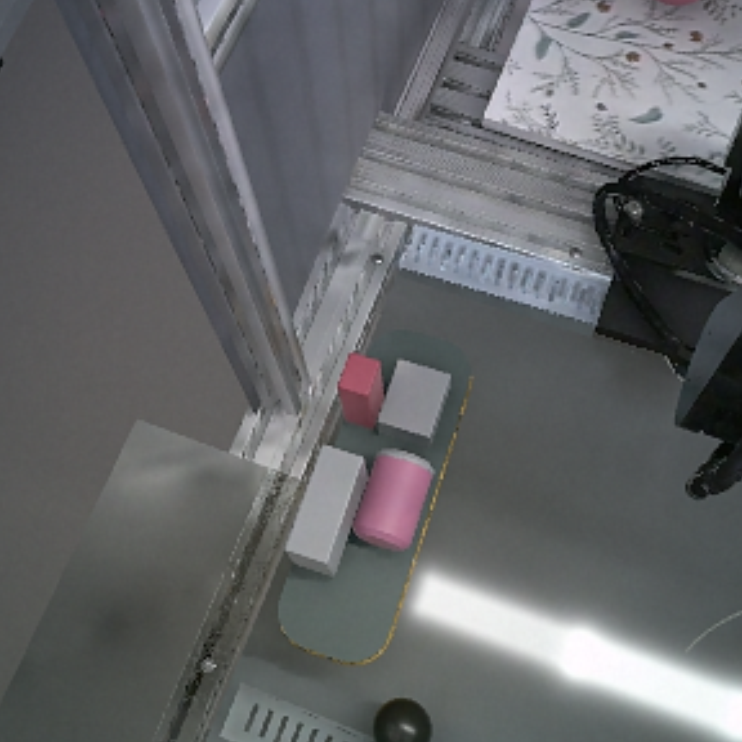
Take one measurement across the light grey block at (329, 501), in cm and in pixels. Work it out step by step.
True span ≈ 8.1 cm
Endpoints: (307, 569), (347, 451)
Span in the image = √((347 - 307)² + (569 - 451)²) = 125 px
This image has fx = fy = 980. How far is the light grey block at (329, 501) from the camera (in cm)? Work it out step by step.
Depth = focal length × true span / span in the image = 980 × 8.1 / 125 = 63.5 cm
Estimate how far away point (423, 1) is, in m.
0.848
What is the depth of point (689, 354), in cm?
70.7
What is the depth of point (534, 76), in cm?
82.8
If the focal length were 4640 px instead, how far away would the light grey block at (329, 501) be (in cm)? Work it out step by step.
Depth = focal length × true span / span in the image = 4640 × 8.1 / 125 = 300.7 cm
